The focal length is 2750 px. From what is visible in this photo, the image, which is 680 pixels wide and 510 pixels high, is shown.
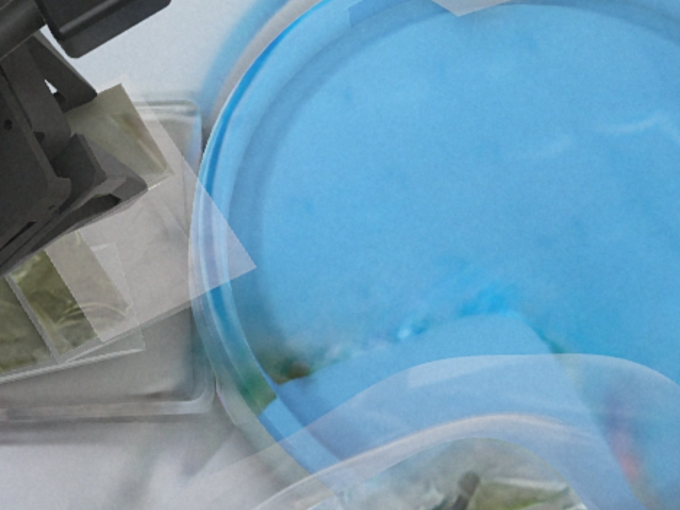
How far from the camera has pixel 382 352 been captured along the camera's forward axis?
128.0 cm

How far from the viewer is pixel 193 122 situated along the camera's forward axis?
53.09 inches

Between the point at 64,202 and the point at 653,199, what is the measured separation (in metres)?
0.426

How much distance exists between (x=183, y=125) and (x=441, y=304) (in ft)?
0.533

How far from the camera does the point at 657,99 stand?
1.357m

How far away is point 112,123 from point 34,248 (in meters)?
0.072

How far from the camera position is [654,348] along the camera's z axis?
4.253 ft

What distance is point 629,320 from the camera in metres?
1.301

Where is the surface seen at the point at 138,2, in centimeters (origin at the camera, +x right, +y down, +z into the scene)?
(-6.8, -8.6, 93.5)

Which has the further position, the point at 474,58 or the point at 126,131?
the point at 474,58

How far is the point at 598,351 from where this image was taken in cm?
129.2

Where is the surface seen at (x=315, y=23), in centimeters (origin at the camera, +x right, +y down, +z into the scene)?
(-1.2, -11.3, 134.6)

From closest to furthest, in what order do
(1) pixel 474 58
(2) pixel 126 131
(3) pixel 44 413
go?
(2) pixel 126 131
(3) pixel 44 413
(1) pixel 474 58

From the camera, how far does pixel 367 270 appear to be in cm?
129.8

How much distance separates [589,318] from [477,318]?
0.175 feet

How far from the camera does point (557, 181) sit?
4.365 ft

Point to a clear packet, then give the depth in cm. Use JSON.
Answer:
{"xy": [161, 236], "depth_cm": 104.1}
